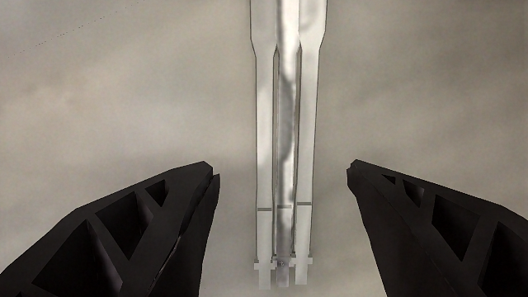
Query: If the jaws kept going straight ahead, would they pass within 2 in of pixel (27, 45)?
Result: Nope.
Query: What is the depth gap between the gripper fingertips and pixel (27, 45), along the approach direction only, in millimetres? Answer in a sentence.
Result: Ignoring sideways offset, pixel (27, 45) is ahead of the fingertips along the approach axis by 21 mm.
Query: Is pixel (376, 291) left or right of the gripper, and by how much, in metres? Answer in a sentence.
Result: Lining my fingers up with pixel (376, 291) takes a sideways move of 0.034 m to the right.
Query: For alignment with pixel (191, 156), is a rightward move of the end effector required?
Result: Nope.
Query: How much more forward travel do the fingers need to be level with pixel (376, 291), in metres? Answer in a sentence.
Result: The forward distance from the fingertips along the approach axis to pixel (376, 291) is 0.021 m.
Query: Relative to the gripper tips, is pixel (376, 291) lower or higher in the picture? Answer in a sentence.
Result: Pixel (376, 291) is lower in the picture.
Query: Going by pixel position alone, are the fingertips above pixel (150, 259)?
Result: Yep.
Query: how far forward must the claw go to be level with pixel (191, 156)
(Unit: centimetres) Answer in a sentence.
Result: Measured along the approach axis, the fingertips are short of pixel (191, 156) by 2.1 cm.
